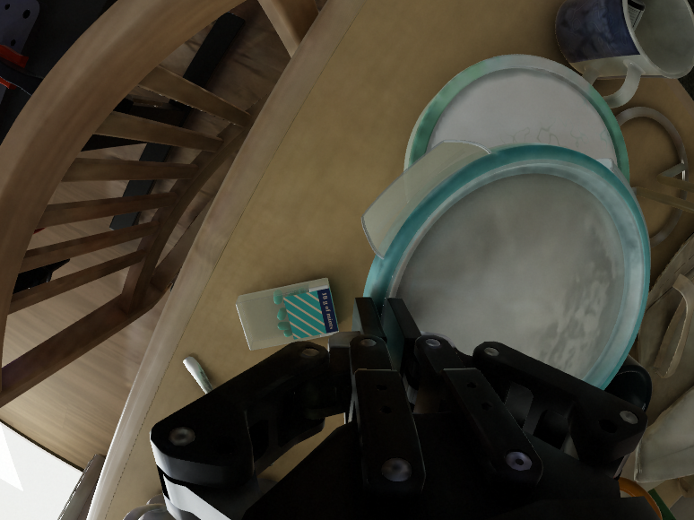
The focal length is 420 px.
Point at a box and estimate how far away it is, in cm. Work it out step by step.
Position in the image: (269, 319)
Opposite edges: (241, 324), (333, 305)
Size in pixels = √((333 − 241)² + (324 − 305)²) = 94 px
Actual size ≈ 7.2 cm
Distance from the camera = focal length × actual size / size in pixels = 420 × 7.2 / 94 = 32.2 cm
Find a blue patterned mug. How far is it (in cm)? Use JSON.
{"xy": [672, 29], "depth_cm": 17.5}
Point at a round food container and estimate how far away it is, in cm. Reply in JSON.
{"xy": [438, 107], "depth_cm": 20.8}
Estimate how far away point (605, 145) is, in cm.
21.1
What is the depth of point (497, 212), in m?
0.162
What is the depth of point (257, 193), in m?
0.298
